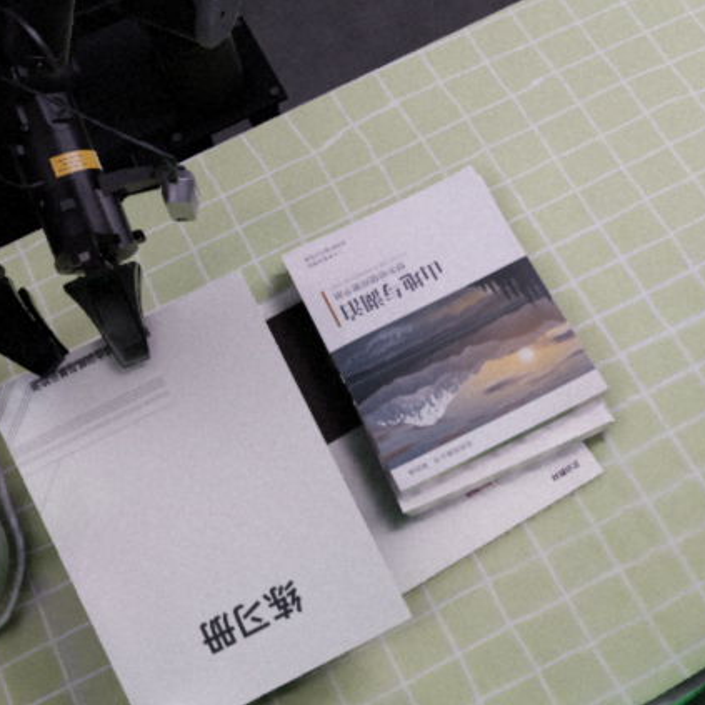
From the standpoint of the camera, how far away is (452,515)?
1.040 m

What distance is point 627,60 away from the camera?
1.194 m

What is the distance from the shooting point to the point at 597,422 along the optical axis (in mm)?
1034

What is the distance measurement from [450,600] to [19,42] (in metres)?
0.535

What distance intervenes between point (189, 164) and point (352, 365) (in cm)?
28.1

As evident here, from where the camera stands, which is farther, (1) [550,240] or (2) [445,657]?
(1) [550,240]

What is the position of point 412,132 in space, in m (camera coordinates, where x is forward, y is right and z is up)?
(1.192, 0.056, 0.205)

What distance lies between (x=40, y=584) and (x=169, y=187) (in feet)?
1.173

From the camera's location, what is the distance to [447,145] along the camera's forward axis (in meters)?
1.181

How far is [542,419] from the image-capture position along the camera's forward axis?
102.8cm

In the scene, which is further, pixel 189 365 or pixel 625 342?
pixel 625 342

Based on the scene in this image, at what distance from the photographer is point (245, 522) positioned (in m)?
0.953

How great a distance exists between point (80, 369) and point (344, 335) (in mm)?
233

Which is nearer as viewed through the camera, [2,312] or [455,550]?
[2,312]

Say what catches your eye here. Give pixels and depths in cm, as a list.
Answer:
- book (465, 385): 104.8 cm

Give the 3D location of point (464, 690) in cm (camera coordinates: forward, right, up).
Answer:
(98.9, 8.5, -25.7)

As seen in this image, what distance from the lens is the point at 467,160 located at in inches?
46.15

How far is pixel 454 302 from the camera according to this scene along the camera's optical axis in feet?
3.538
